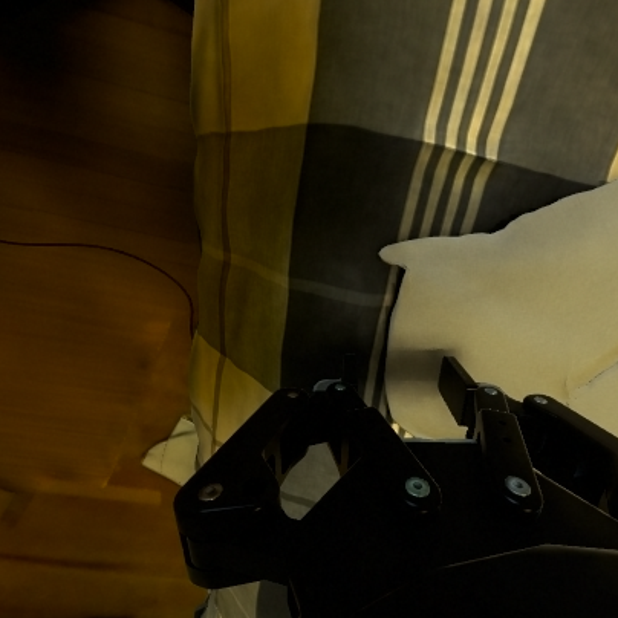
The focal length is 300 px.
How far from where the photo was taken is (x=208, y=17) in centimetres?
21.5

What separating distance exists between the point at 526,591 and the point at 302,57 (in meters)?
0.203

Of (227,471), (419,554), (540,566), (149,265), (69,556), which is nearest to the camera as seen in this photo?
(540,566)

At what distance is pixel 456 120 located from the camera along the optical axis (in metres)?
0.142

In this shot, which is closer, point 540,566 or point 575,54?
point 540,566

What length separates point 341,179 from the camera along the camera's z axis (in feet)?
0.508

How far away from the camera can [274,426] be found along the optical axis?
9.6 centimetres

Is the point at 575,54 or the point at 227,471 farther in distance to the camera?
the point at 575,54

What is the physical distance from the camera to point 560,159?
13.7 centimetres

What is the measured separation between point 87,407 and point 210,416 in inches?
36.18

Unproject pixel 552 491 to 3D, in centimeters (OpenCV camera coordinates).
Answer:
(6.6, 5.0, 6.3)

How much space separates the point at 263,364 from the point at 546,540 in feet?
0.571

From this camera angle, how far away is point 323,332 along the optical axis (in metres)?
0.177

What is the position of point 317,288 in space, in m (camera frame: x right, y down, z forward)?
(0.010, -0.008, 0.171)

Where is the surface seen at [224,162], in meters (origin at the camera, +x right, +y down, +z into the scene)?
(-0.047, -0.091, 0.225)

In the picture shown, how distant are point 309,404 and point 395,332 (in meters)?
0.072

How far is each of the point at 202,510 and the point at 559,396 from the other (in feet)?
0.670

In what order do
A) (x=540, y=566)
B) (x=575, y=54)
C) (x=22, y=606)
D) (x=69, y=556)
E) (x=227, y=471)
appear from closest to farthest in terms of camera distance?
(x=540, y=566) → (x=227, y=471) → (x=575, y=54) → (x=69, y=556) → (x=22, y=606)

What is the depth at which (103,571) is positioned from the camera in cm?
117.9

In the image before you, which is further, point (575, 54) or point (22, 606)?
point (22, 606)

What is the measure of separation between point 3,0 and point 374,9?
90.9 centimetres

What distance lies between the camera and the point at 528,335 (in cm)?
15.1

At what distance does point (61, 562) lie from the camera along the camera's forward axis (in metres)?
1.186
